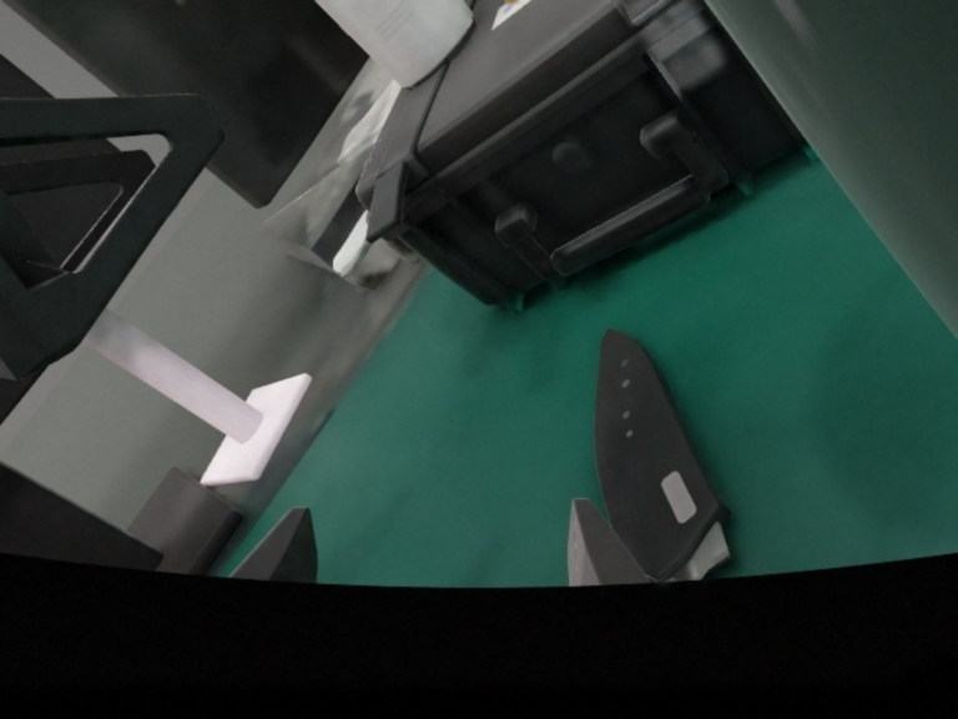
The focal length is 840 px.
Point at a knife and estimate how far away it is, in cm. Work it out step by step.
Position in the image: (644, 428)
Edges: (599, 481), (692, 436)
Span in the image = √((692 − 599)² + (481 − 436)²) = 103 px
Physical span ≈ 4.7 cm
Depth = focal length × physical span / span in the image = 840 × 4.7 / 103 = 38.3 cm
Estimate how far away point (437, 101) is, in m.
0.476
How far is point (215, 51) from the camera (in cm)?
72.3
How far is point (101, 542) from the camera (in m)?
0.639
